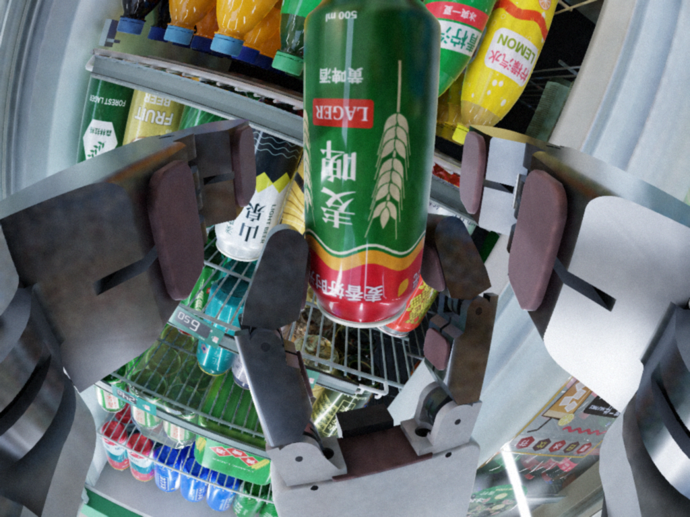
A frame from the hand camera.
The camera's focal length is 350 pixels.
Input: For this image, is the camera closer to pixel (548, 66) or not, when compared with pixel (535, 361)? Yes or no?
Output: No.
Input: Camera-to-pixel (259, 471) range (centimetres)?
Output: 52.1 cm.
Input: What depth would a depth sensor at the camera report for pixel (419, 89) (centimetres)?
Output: 13.2 cm.
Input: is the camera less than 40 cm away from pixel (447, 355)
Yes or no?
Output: Yes.
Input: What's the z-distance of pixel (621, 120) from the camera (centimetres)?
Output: 21.7 cm.
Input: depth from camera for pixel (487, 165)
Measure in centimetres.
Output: 10.8 cm.
